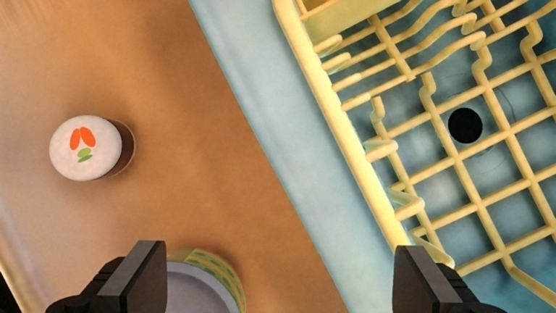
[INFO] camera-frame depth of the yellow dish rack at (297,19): 7.9 in.
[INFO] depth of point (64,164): 10.2 in.
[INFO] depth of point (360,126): 10.4 in.
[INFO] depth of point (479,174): 10.4 in.
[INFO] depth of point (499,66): 10.4 in.
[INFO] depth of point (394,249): 8.0 in.
